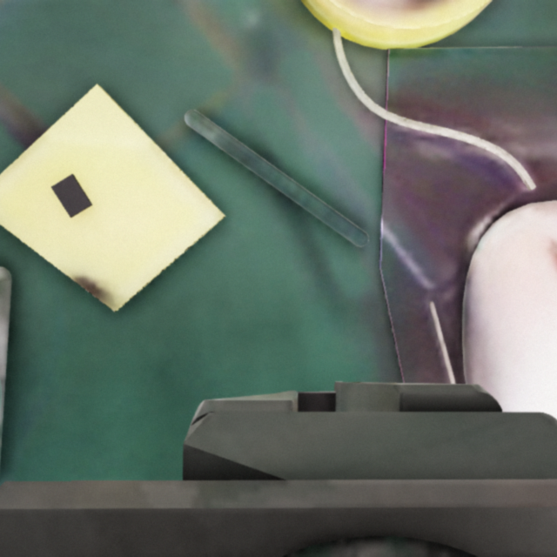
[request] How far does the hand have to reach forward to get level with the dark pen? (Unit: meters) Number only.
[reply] 0.035
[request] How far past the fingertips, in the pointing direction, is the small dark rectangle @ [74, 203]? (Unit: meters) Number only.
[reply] 0.036
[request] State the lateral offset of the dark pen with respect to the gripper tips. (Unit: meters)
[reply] left: 0.023
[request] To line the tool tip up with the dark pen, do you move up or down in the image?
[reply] up
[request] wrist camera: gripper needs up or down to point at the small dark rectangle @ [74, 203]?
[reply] up
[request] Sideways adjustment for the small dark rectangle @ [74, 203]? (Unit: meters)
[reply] left: 0.100
